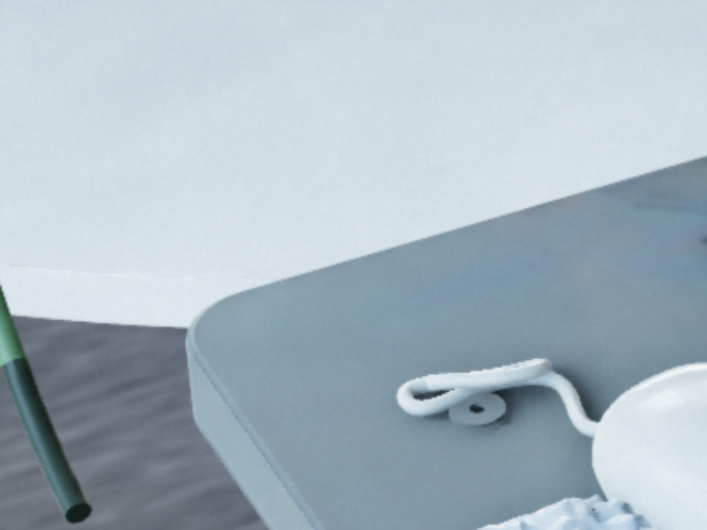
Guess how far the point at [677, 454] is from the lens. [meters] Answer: The camera is 1.73 metres from the point at [677, 454].
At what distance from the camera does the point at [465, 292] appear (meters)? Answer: It's 1.84 metres away.
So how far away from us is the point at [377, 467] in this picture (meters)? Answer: The camera is 1.78 metres from the point at [377, 467].
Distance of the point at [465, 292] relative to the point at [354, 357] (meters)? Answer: Just about 0.04 metres.
